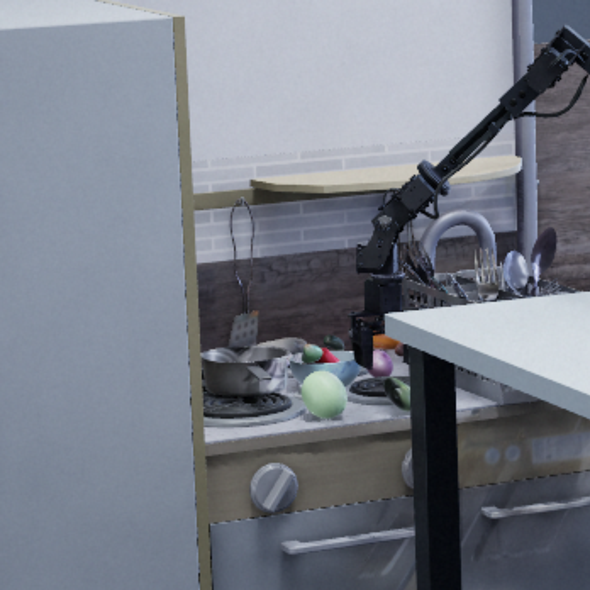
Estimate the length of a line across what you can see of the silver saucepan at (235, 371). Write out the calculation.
Physical size ≈ 10.1 cm
Edges: (203, 371), (287, 371)
Size in the image = 287 − 203 = 84 px
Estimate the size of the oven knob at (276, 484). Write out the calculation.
Physical size ≈ 6.0 cm
Edges: (256, 505), (291, 470)
Size in the image = √((291 − 256)² + (505 − 470)²) = 49 px
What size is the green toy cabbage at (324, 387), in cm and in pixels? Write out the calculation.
Physical size ≈ 5.5 cm
Edges: (324, 371), (324, 418)
Size in the image = 418 − 371 = 47 px
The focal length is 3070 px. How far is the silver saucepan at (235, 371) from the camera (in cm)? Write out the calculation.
Depth = focal length × physical size ÷ size in the image = 3070 × 10.1 ÷ 84 = 369.1 cm
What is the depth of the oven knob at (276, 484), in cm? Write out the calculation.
Depth = focal length × physical size ÷ size in the image = 3070 × 6.0 ÷ 49 = 375.9 cm
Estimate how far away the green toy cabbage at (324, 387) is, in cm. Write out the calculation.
Depth = focal length × physical size ÷ size in the image = 3070 × 5.5 ÷ 47 = 359.3 cm
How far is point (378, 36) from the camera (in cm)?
396.4
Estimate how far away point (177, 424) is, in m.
3.502
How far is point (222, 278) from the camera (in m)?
3.924
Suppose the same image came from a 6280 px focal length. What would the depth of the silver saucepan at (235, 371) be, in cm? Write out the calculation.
Depth = focal length × physical size ÷ size in the image = 6280 × 10.1 ÷ 84 = 755.1 cm
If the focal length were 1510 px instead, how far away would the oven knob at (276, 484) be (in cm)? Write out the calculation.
Depth = focal length × physical size ÷ size in the image = 1510 × 6.0 ÷ 49 = 184.9 cm
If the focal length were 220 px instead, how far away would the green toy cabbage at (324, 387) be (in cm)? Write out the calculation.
Depth = focal length × physical size ÷ size in the image = 220 × 5.5 ÷ 47 = 25.7 cm
